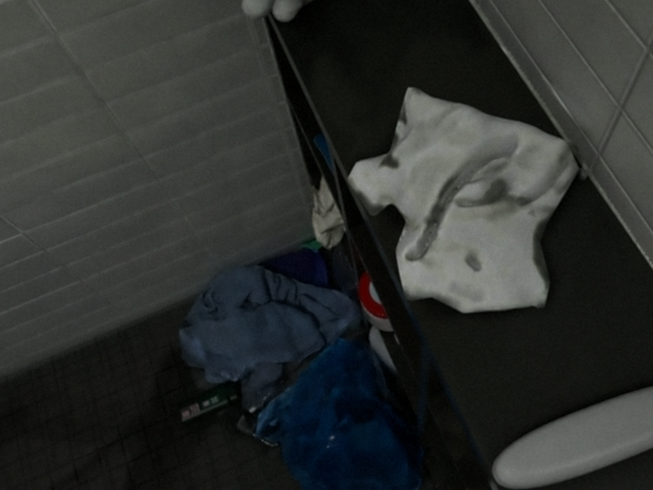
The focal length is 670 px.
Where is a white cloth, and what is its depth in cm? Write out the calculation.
Location: (483, 176)
Opposite edges: (350, 173), (541, 236)
Span in pixels = √((541 − 350)² + (236 − 173)²) = 201 px
Physical span ≈ 18.9 cm
Depth = focal length × physical span ÷ span in pixels = 670 × 18.9 ÷ 201 = 63.0 cm
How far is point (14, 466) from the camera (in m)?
1.40
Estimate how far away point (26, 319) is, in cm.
133.4
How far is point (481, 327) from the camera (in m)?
0.58
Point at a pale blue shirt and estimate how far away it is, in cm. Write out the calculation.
Location: (251, 323)
Opposite edges: (250, 265), (279, 362)
Span in pixels = √((279 − 250)² + (362 − 265)²) = 101 px
Physical span ≈ 22.9 cm
Depth = focal length × physical span ÷ span in pixels = 670 × 22.9 ÷ 101 = 151.9 cm
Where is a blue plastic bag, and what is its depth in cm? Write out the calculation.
Location: (334, 459)
Opposite edges: (299, 482), (396, 401)
Span in pixels = √((396 − 299)² + (482 − 401)²) = 126 px
Physical span ≈ 22.3 cm
Depth = focal length × physical span ÷ span in pixels = 670 × 22.3 ÷ 126 = 118.6 cm
